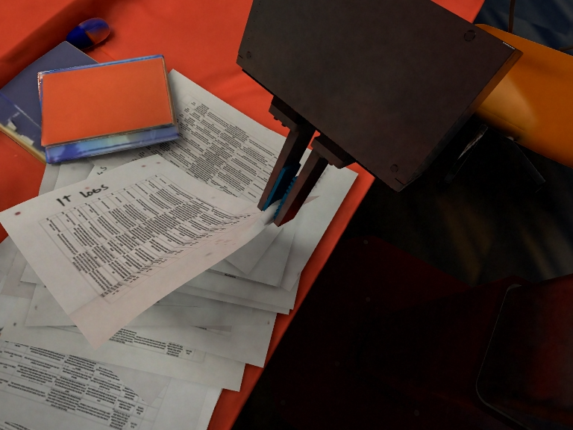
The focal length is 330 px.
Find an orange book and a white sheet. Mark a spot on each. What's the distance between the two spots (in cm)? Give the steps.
Orange book: pixel (87, 102), depth ≈ 52.1 cm
White sheet: pixel (198, 302), depth ≈ 45.2 cm
Difference in the image plane ≈ 35.8 cm
Depth difference = 52.1 − 45.2 = 6.9 cm
Straight-line distance = √(difference in the image plane² + depth difference²) = √(35.8² + 6.9²) = 36.5 cm
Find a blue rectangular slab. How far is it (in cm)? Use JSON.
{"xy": [57, 150], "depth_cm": 49.4}
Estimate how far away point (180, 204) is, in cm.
41.7
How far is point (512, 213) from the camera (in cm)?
128.7
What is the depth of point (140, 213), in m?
0.40
